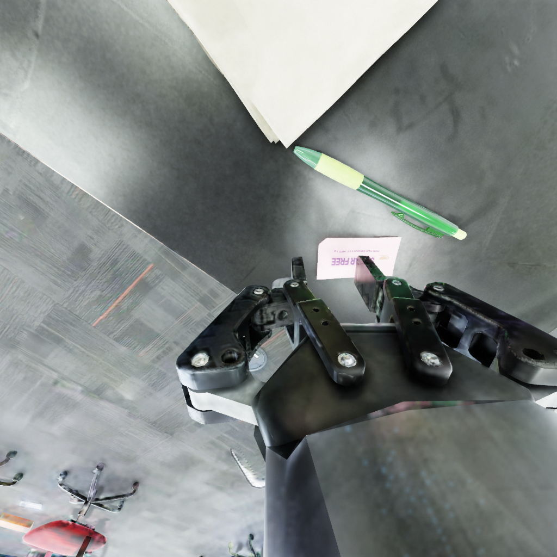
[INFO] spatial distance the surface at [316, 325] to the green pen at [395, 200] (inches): 4.8
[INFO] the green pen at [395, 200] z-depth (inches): 6.6
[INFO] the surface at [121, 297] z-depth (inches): 55.5
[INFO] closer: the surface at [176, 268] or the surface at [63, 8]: surface at [63, 8]
